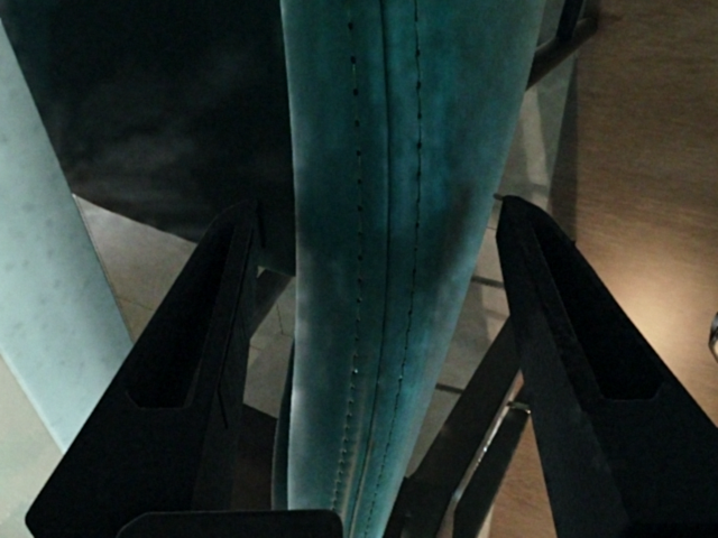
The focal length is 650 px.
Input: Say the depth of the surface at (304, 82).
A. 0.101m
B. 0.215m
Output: A
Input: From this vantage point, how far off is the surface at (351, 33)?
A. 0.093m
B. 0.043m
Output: A
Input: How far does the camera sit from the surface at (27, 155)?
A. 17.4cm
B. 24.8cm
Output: A
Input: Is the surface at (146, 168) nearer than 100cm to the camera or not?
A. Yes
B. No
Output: A
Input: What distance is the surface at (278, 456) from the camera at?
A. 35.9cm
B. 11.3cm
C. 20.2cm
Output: A
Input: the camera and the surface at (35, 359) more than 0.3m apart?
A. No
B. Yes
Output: A
